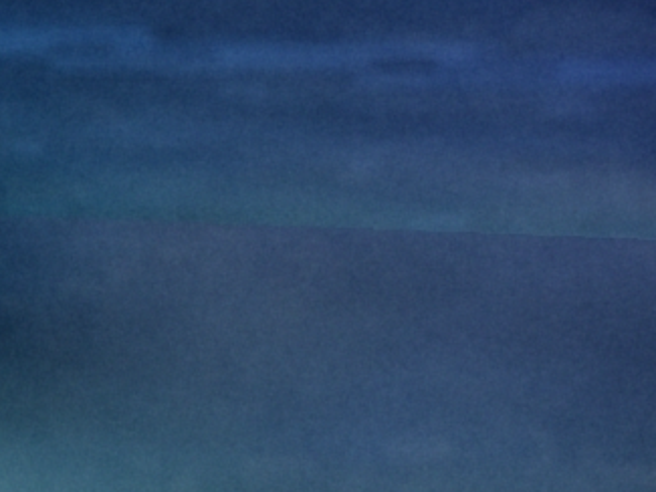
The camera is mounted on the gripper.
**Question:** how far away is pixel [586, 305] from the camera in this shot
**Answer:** Along the camera's viewing axis, pixel [586, 305] is 104 mm out.

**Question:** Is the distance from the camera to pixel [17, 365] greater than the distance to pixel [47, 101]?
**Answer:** Yes.

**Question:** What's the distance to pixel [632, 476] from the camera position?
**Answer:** Seen from the camera, pixel [632, 476] lies at a depth of 126 mm.

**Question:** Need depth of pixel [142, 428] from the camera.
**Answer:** Looking through the camera, pixel [142, 428] is about 122 mm away.

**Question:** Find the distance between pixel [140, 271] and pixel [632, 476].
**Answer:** The actual distance between pixel [140, 271] and pixel [632, 476] is close to 50 mm.

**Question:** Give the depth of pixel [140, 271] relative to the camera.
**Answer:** The depth of pixel [140, 271] is 103 mm.

